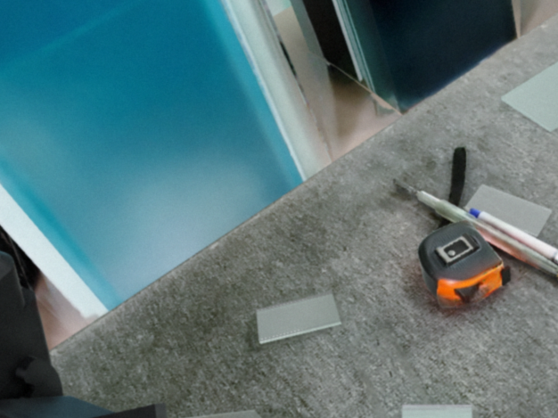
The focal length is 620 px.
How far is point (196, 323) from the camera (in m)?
0.573
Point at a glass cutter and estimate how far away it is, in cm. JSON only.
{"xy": [520, 252], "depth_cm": 52.7}
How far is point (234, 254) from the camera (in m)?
0.618
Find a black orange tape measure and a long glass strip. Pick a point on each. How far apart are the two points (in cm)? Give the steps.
Black orange tape measure: pixel (462, 275), depth: about 49.8 cm
Long glass strip: pixel (542, 102), depth: about 64.5 cm
Gap across the image: about 20.0 cm
Depth gap = 64.5 - 49.8 = 14.7 cm
Straight-line distance = sqrt(gap across the image^2 + depth gap^2) = sqrt(20.0^2 + 14.7^2) = 24.8 cm
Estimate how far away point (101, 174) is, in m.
1.375
